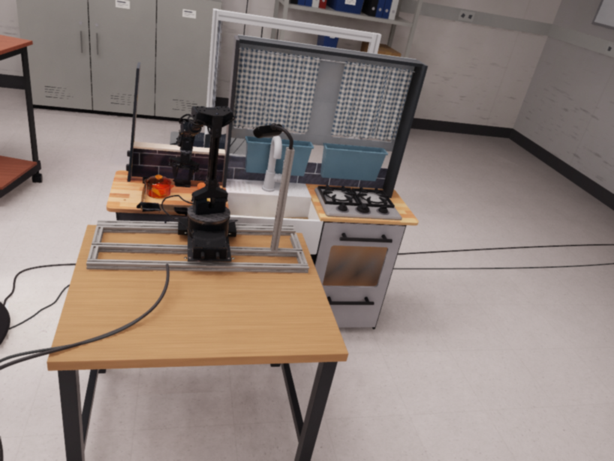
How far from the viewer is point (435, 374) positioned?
196.9cm

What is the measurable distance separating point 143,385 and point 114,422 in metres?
0.162

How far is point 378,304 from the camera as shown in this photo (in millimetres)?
2056

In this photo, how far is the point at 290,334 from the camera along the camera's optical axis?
4.121ft

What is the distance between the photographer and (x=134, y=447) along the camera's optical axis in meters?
1.493

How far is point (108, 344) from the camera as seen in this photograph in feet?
3.689

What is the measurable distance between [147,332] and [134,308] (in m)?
0.092

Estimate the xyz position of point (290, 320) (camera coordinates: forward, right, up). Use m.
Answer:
(1.303, -0.042, -0.231)

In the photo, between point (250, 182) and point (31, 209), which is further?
point (31, 209)

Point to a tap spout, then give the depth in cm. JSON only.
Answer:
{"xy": [275, 143], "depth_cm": 176.1}

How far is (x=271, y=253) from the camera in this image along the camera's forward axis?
154.5 centimetres

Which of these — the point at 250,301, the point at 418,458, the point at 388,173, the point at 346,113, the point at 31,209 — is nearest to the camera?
the point at 250,301

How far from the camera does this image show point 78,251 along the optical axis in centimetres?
227.3

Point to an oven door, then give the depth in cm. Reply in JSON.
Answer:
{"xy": [346, 260], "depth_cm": 192.1}

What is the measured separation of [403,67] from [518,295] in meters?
1.374

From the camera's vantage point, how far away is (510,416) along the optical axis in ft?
6.051

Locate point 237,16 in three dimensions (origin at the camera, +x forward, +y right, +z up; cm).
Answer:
(214.7, -29.6, 90.6)

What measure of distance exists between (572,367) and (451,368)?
56.3cm

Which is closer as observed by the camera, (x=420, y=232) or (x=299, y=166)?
(x=299, y=166)
